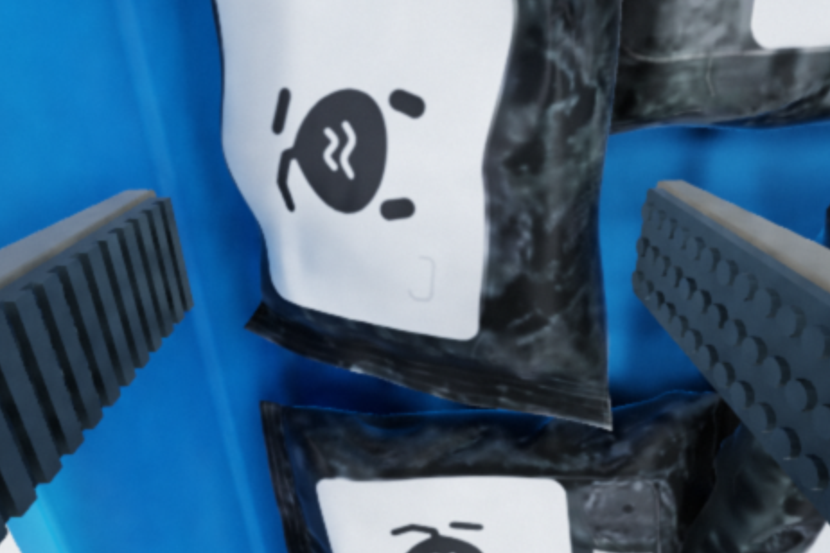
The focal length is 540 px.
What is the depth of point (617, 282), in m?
0.14
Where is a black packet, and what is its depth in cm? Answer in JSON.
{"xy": [478, 146], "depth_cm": 9.2}
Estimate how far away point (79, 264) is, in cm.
6.1
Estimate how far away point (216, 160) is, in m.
0.12
